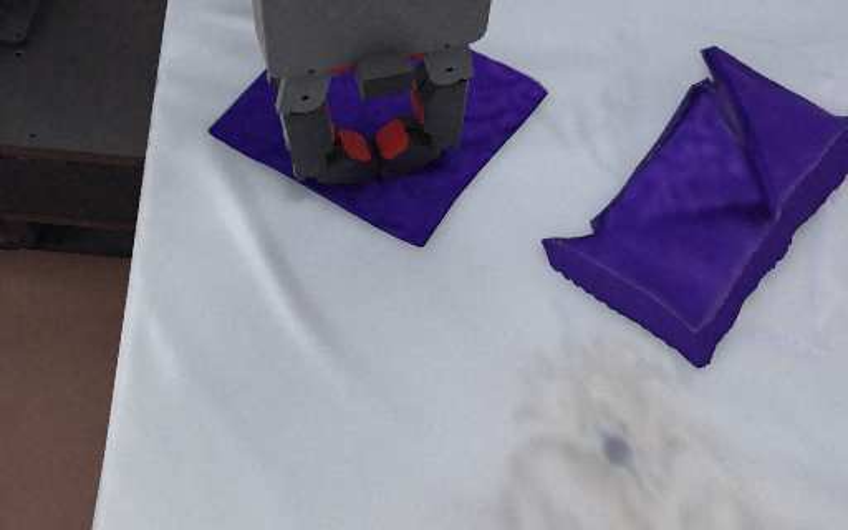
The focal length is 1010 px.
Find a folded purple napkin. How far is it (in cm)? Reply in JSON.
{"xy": [701, 221], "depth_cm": 90.9}
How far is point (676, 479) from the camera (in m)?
0.802
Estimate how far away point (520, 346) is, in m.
0.855
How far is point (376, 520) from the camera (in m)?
0.767
